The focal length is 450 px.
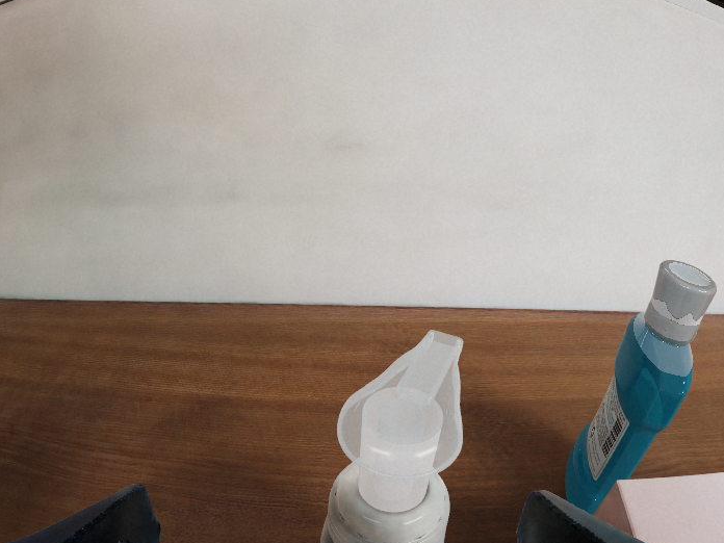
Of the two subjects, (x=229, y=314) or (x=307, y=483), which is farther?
(x=229, y=314)

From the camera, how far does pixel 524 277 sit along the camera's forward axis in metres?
0.47

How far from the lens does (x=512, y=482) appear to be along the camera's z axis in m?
0.28

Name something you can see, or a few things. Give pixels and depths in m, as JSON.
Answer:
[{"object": "teal mouthwash bottle", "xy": [602, 453], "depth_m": 0.230}]

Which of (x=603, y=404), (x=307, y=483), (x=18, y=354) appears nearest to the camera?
(x=603, y=404)

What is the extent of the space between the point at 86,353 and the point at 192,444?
176 millimetres

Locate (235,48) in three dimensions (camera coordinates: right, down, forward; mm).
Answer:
(-109, -198, 358)

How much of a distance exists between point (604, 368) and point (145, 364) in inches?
17.25

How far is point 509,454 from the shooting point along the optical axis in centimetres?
30.4

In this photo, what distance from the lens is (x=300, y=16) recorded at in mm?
347

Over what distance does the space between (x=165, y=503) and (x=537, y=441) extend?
0.27 meters

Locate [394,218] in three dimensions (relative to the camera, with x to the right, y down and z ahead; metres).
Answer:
(0.032, -0.051, 0.437)

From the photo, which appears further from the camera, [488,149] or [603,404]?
[488,149]

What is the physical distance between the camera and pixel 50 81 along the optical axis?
354 mm

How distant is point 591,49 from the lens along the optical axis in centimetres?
35.6

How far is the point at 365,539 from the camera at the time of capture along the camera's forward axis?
0.12m

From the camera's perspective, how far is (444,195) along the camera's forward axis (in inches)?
16.76

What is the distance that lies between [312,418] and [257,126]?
258 mm
